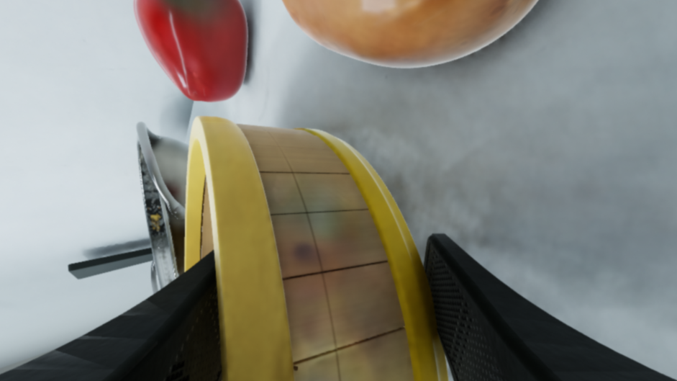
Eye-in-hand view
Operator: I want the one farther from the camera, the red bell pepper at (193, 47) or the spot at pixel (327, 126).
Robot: The red bell pepper at (193, 47) is further away.
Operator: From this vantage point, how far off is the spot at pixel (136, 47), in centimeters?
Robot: Roughly 32.6 cm from the viewpoint.
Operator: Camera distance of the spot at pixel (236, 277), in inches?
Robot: 2.8 in, roughly.
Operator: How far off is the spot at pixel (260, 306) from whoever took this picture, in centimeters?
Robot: Estimated at 7.1 cm.
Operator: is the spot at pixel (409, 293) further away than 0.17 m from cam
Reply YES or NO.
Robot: NO
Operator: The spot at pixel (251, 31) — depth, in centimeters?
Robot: About 24.0 cm from the camera.
